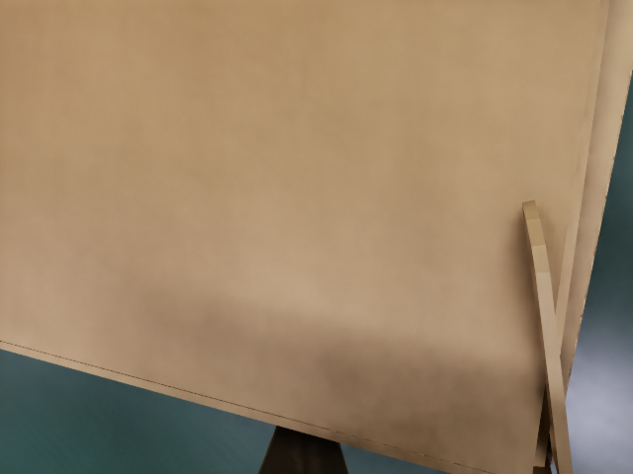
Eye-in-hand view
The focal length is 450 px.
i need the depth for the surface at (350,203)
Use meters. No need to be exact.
0.07
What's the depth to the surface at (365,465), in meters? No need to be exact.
0.14
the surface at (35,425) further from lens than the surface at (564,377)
Yes.
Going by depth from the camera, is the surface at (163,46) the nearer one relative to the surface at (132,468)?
Yes.
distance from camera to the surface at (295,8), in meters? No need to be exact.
0.08
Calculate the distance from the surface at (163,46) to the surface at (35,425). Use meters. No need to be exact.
0.17
